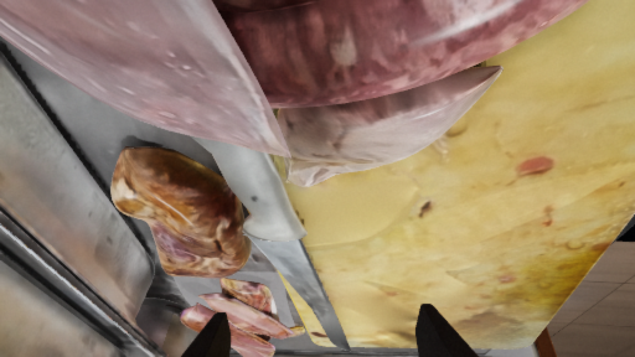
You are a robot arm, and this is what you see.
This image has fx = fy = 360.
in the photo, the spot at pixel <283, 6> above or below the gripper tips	above
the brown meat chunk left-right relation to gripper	left
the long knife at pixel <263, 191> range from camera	24 centimeters
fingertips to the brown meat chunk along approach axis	13 centimeters
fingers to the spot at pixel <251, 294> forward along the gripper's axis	19 centimeters
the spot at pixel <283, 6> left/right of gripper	left
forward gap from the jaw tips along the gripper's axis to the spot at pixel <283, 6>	9 centimeters
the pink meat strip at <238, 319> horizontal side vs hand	left
